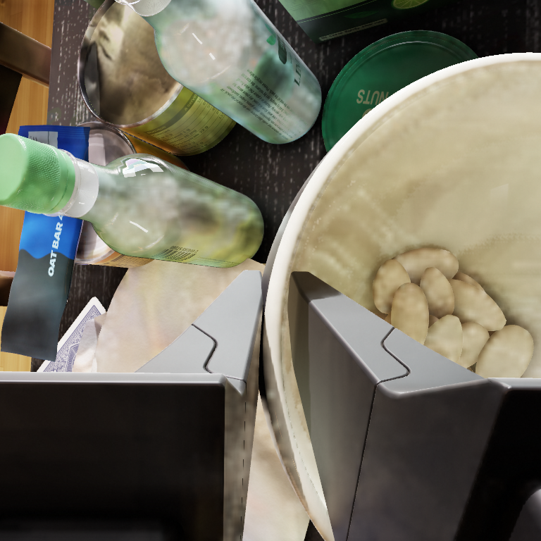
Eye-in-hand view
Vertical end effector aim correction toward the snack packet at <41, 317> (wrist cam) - down
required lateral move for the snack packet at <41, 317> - left
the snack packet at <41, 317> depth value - 289 millimetres
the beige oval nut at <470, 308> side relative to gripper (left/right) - right
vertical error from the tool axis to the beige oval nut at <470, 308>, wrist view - 21 millimetres down
